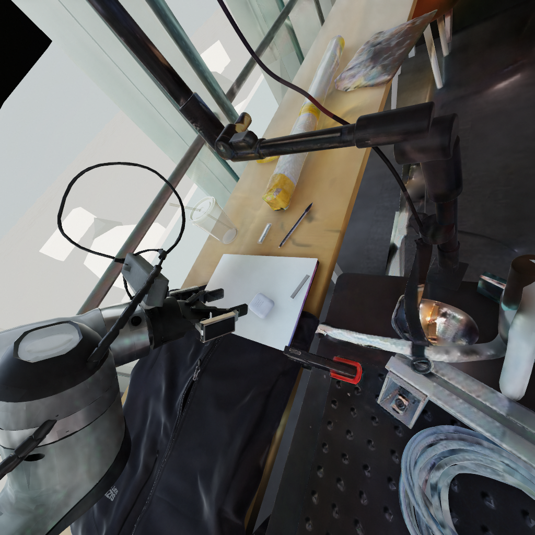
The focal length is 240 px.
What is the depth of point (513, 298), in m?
0.223
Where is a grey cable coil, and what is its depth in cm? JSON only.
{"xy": [421, 483], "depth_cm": 22.9}
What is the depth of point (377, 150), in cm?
23.0
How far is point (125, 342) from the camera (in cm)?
31.6
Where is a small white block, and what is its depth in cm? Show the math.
Pixel: (266, 304)
Opposite edges: (255, 313), (267, 296)
Size in pixels = sqrt((267 - 255)^2 + (313 - 296)^2) = 21 px
True size ≈ 4.2 cm
Depth = focal length * true size / size in pixels = 240 * 4.2 / 21 = 48.0 cm
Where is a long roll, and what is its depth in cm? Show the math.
Pixel: (282, 187)
Opposite edges: (272, 174), (296, 183)
Size in pixels = sqrt((296 - 272)^2 + (183 - 174)^2) = 26 px
True size ≈ 7.3 cm
Depth = focal length * true size / size in pixels = 240 * 7.3 / 26 = 67.4 cm
